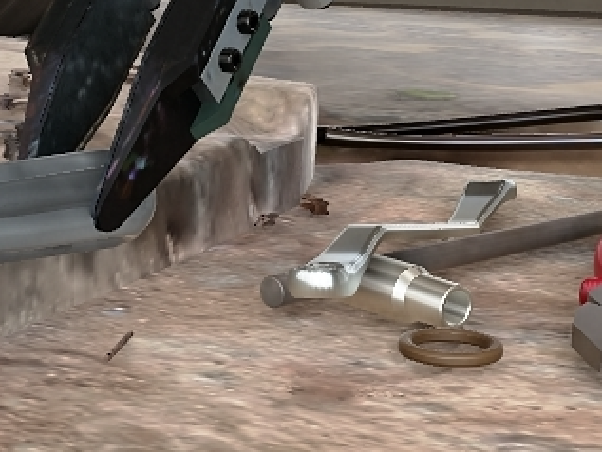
(1) Let me know how far beyond point (x=179, y=73) the chrome ring spanner @ (x=348, y=261) sits along the viewing direction. Measure in mm. Tell me briefly.
Solution: In this image, the chrome ring spanner @ (x=348, y=261) is behind point (x=179, y=73) by roughly 191 millimetres.
(2) So how far away from us is point (x=213, y=40) in this picture in mm? Tell me briefly.
Solution: Point (x=213, y=40) lies at roughly 290 millimetres from the camera.
(3) Camera-to-point (x=25, y=147) range in mm? Tell me briefly.
Solution: Point (x=25, y=147) lies at roughly 296 millimetres from the camera.
(4) How far off is the chrome ring spanner @ (x=348, y=261) from point (x=141, y=158) in mm? Tell me briefly.
Solution: The segment joining point (x=141, y=158) and the chrome ring spanner @ (x=348, y=261) has a length of 197 millimetres.
(5) How far is point (x=213, y=40) away from point (x=266, y=156) in mm? Tell me briefly.
Solution: The estimated distance from point (x=266, y=156) to point (x=213, y=40) is 352 millimetres.
(6) Quick one: depth of point (x=141, y=158) in mm? Tell me briefly.
Solution: Along the camera's viewing axis, point (x=141, y=158) is 286 millimetres out.
(7) Depth to point (x=564, y=283), please. Measure in mm. Tell me briefly.
Solution: Point (x=564, y=283) lies at roughly 559 millimetres from the camera.
(8) how far away is point (x=82, y=226) from the camera in this shot
Measure in mm. Tell me briefly.
Solution: The distance between the lens and point (x=82, y=226) is 280 millimetres.
